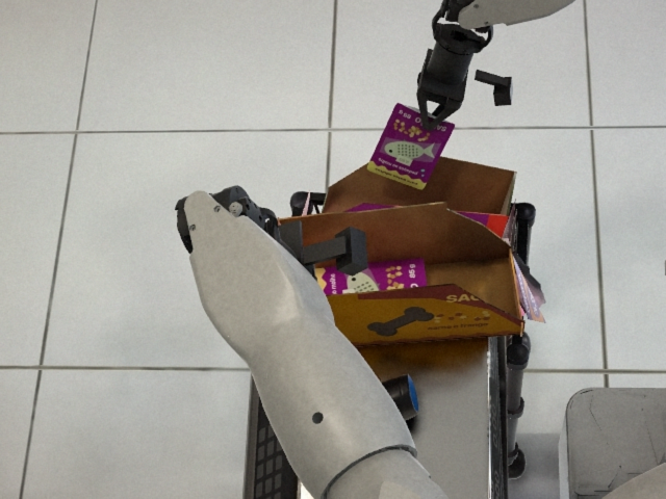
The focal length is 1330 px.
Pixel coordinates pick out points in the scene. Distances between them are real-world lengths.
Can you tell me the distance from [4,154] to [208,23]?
557 millimetres

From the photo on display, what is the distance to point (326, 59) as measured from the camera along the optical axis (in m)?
3.01

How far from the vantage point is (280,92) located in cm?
298.1

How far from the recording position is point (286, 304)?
1.19m

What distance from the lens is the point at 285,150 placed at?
2909 mm

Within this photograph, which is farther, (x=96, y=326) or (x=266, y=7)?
(x=266, y=7)

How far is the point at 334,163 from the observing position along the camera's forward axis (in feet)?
9.46

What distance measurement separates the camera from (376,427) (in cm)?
111.5

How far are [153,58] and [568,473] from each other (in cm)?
140.1

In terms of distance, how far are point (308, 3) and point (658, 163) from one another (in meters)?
0.89

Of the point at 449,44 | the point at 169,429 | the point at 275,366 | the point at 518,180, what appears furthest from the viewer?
the point at 518,180

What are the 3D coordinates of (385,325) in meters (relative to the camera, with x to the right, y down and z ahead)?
(0.061, 0.089, 1.548)

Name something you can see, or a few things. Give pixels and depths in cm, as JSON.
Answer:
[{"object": "purple cat food pouch", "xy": [415, 149], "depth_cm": 203.0}]

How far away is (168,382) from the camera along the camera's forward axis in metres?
2.68

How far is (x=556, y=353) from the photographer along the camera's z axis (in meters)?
2.64

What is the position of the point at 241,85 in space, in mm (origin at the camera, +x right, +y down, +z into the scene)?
(-206, -370, 2997)

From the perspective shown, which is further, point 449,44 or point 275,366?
point 449,44

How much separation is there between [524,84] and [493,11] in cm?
114.6
